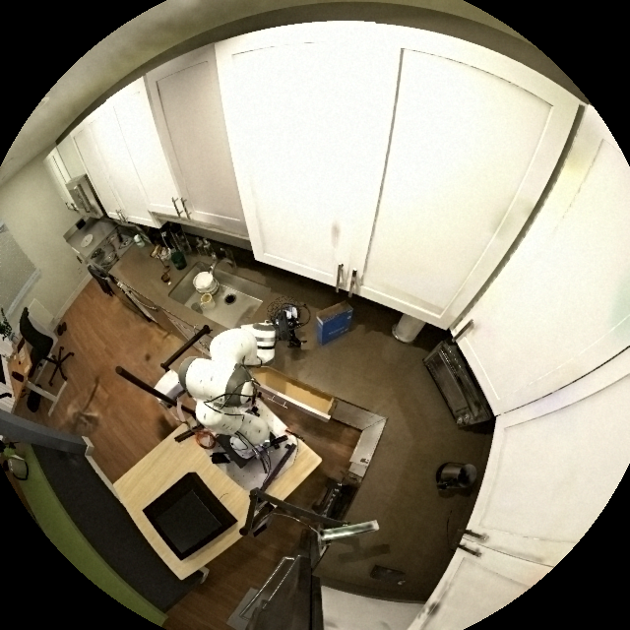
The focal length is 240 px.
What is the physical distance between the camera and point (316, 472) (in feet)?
5.532

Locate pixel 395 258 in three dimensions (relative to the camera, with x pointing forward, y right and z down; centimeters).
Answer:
(74.4, 26.4, -18.6)

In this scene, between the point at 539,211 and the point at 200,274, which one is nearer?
the point at 539,211

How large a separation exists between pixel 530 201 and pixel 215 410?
0.969 meters

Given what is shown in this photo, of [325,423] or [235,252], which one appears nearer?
[235,252]

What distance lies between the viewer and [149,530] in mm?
745

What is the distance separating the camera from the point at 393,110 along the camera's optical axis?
382 millimetres

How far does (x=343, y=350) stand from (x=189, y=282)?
1.310m

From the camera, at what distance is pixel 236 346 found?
63.7 centimetres

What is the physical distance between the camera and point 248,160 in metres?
0.660

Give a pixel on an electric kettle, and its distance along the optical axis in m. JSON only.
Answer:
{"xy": [455, 479], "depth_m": 0.745}

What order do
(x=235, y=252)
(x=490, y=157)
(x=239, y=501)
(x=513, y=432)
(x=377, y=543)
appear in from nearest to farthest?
1. (x=490, y=157)
2. (x=513, y=432)
3. (x=377, y=543)
4. (x=239, y=501)
5. (x=235, y=252)

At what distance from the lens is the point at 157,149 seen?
0.722 m

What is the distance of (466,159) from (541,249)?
29.7 centimetres

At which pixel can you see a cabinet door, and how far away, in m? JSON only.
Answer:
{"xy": [429, 216], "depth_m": 0.567}

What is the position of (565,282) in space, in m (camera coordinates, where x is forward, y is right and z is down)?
(0.350, 0.609, -0.080)

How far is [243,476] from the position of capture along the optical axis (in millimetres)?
1008

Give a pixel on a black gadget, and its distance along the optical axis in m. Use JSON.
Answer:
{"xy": [389, 576], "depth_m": 0.598}

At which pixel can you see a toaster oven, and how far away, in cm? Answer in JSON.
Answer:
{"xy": [451, 392], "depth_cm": 104.4}

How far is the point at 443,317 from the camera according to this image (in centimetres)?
82.7

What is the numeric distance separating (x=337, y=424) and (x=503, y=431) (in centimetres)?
151.2
